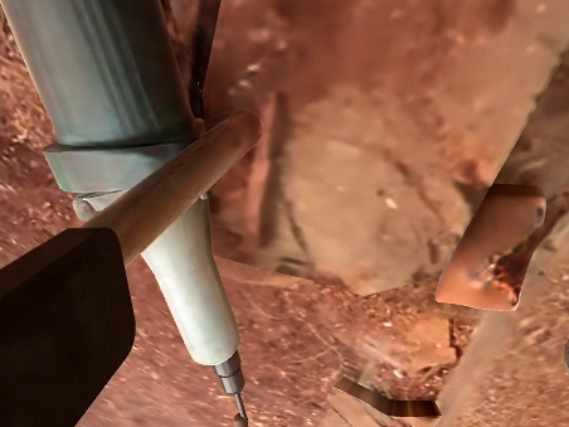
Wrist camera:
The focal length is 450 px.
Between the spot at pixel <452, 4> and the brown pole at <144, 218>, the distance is 144 millimeters.
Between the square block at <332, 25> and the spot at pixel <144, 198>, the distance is 108 millimeters.
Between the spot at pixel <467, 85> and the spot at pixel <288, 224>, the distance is 126 millimeters.
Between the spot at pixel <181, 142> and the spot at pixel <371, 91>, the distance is 90 millimeters.
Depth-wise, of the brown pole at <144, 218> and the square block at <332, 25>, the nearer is the brown pole.
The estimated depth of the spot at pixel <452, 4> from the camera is 175 millimeters.
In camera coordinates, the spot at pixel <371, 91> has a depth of 207 millimeters.
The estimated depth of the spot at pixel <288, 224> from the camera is 266 millimeters.
